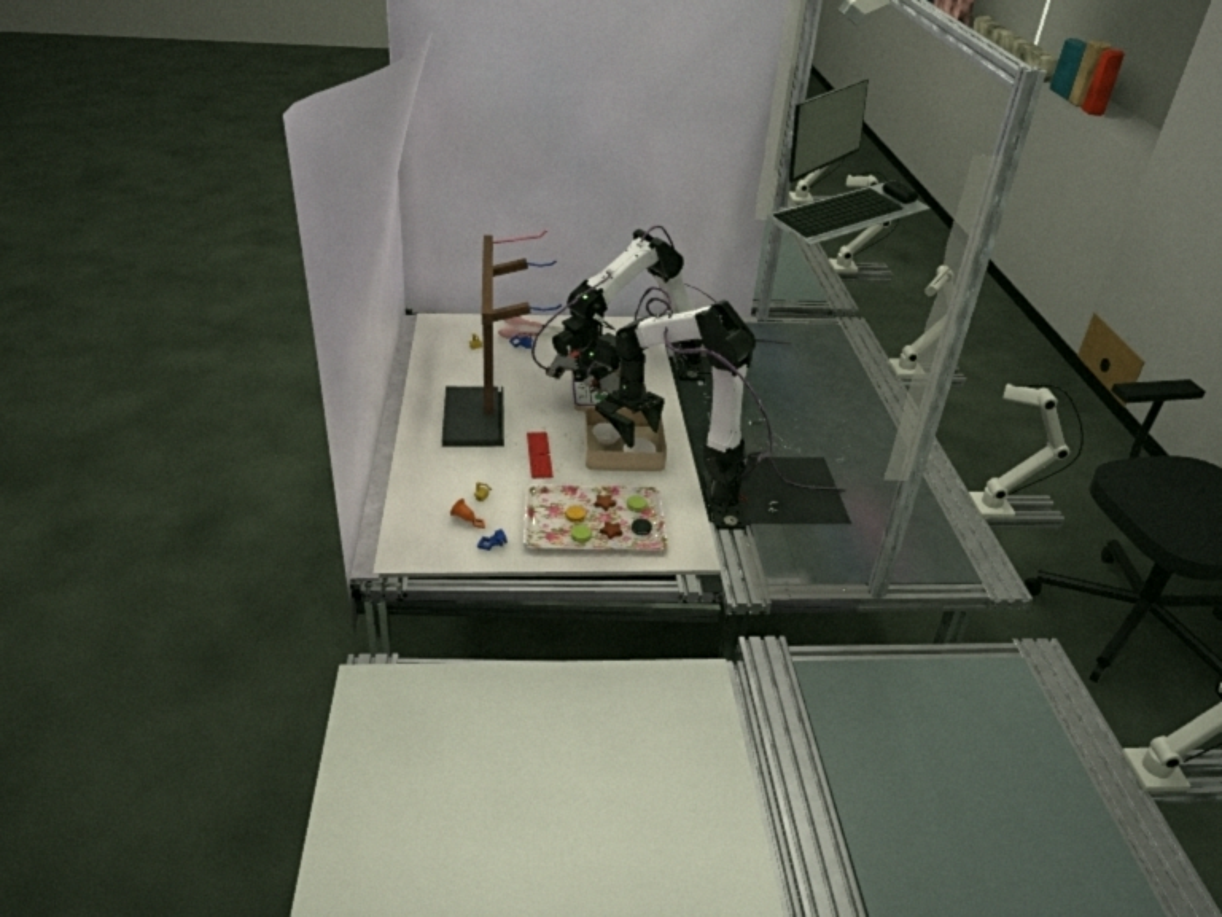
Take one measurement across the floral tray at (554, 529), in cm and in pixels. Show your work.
Actual size ≈ 30.4 cm
Opposite edges: (523, 516), (664, 518)
Size in pixels = √((664 - 523)² + (518 - 516)²) = 141 px
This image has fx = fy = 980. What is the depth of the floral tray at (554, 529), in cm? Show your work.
Depth = focal length · actual size / size in pixels = 980 · 30.4 / 141 = 211.3 cm
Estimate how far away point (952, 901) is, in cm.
145.7
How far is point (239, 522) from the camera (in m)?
3.204
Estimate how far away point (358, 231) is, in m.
1.701
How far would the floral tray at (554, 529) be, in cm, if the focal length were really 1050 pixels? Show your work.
Depth = focal length · actual size / size in pixels = 1050 · 30.4 / 141 = 226.4 cm
